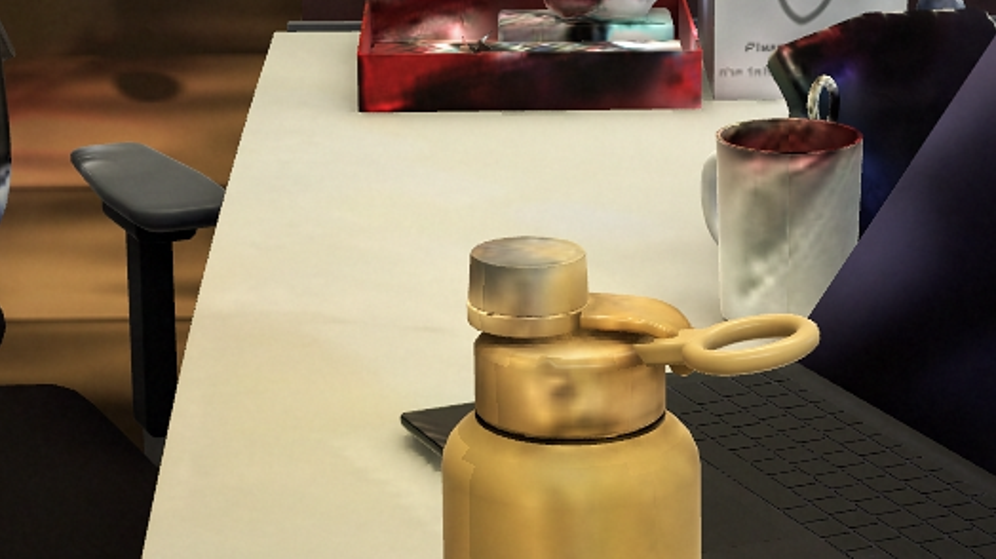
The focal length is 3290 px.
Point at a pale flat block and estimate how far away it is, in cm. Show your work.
Pixel: (624, 31)
Edges: (498, 26), (672, 24)
Apparent size = sqrt((672 - 498)**2 + (26 - 24)**2) = 174 px
Physical size ~ 13.7 cm
Distance from the camera = focal length * physical size / apparent size = 3290 * 13.7 / 174 = 259.0 cm
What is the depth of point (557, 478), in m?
1.09
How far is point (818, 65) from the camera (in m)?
2.03
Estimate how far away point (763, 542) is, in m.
1.53
